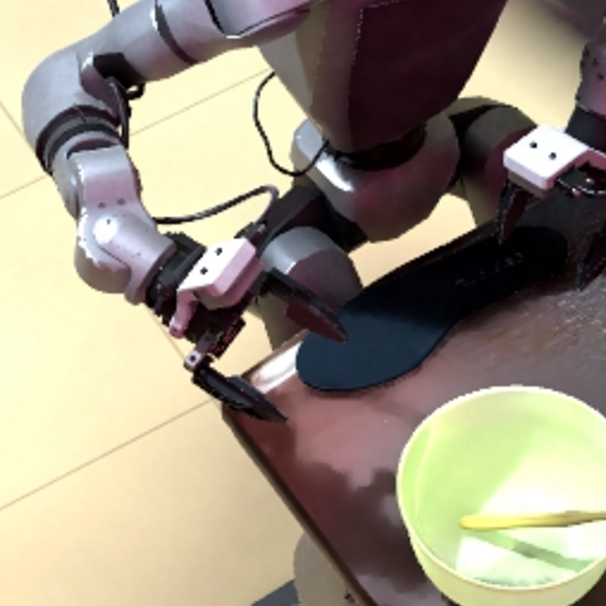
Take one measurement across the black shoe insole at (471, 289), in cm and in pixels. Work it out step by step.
Real span ≈ 26.6 cm
Edge pixels: (298, 376), (567, 242)
Apparent span = √((567 − 298)² + (376 − 242)²) = 301 px
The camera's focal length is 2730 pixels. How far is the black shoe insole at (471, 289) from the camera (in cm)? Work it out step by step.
Depth = focal length × real span ÷ apparent span = 2730 × 26.6 ÷ 301 = 241.3 cm
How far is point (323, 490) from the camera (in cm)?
222.1
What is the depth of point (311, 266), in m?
2.418
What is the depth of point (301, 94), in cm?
228.0
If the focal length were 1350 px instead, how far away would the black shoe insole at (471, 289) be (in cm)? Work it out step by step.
Depth = focal length × real span ÷ apparent span = 1350 × 26.6 ÷ 301 = 119.3 cm
